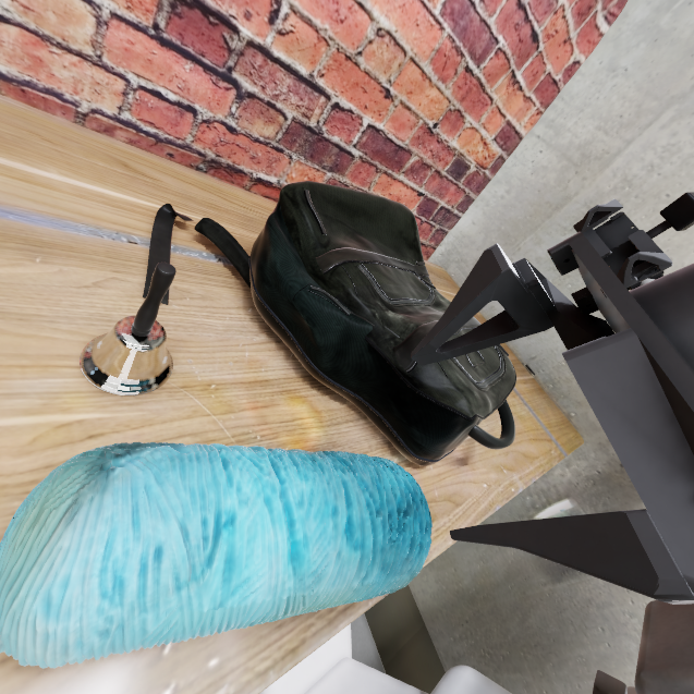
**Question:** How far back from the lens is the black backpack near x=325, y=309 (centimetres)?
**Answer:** around 38.5cm

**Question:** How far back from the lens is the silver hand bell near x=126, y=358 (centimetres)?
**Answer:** around 28.6cm

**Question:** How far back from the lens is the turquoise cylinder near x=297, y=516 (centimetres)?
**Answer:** around 21.8cm

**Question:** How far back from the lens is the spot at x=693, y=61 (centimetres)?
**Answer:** around 78.8cm

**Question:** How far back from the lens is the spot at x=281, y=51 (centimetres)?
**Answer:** around 50.8cm

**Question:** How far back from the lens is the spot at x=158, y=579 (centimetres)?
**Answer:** around 17.2cm

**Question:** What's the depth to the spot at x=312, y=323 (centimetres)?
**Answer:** around 38.7cm

